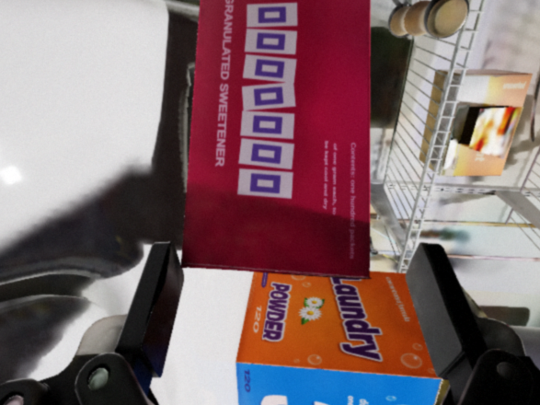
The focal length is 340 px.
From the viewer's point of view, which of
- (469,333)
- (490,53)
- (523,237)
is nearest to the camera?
(469,333)

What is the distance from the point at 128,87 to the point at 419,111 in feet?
2.936

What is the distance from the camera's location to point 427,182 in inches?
38.16

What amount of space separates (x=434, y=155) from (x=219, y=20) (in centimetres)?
61.6

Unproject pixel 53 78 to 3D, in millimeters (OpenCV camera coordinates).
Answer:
(-58, -33, 93)

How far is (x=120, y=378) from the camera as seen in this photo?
81 mm

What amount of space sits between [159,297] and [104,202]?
0.125ft

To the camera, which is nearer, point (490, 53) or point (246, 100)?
point (246, 100)

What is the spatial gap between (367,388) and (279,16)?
35.8 cm

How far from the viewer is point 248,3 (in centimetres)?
13.1

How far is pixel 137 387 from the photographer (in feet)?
0.263

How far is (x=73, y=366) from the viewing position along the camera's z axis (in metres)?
0.089

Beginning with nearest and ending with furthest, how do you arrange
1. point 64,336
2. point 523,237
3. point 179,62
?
point 64,336 → point 179,62 → point 523,237

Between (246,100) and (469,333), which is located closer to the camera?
(469,333)

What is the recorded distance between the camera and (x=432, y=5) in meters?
0.192

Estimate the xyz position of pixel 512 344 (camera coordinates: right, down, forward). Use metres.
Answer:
(0.067, 0.039, 0.091)

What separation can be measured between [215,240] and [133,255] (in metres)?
0.035

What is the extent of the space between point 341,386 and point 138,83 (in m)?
0.350

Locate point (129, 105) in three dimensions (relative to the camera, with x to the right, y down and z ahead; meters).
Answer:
(-0.047, -0.032, 0.115)

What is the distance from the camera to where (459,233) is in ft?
3.456

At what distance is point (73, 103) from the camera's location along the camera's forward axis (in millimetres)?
98

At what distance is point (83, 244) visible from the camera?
111 mm

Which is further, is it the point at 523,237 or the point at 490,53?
the point at 523,237
